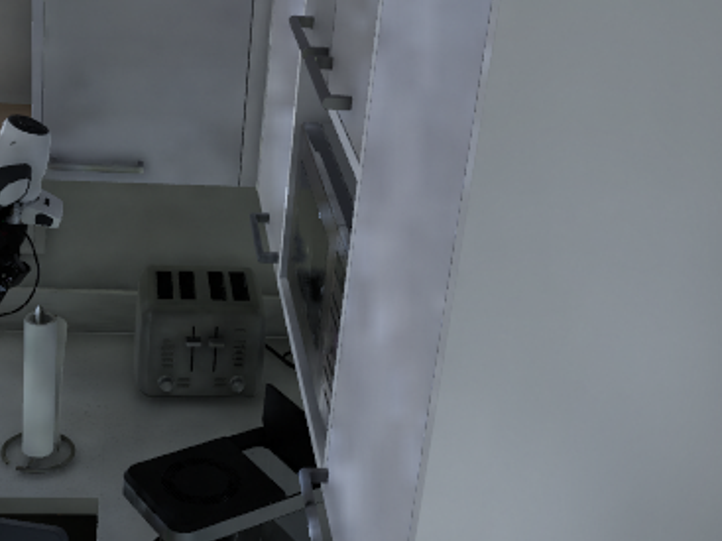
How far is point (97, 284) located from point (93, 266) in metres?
0.045

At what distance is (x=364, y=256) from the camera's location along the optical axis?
132.9 cm

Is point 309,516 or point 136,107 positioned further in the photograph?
point 136,107

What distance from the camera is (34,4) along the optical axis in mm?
2219

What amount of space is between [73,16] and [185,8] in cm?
20.2

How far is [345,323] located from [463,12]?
53.3 cm

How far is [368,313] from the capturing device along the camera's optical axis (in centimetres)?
129.8

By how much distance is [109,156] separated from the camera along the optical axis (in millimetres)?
2363

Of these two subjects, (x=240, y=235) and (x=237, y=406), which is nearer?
(x=237, y=406)

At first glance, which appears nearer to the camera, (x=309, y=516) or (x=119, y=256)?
(x=309, y=516)

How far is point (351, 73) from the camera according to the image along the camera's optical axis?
145.0 cm

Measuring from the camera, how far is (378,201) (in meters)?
1.268

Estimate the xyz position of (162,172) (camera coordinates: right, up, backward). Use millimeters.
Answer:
(-379, 187, -2394)

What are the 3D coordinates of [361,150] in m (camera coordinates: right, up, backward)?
(0.000, 0.131, -1.375)

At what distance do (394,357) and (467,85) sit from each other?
312 millimetres

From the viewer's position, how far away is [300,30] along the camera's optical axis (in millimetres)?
1685

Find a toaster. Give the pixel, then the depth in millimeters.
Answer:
[213,303], 2616 millimeters

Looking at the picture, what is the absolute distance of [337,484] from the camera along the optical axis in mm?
1442
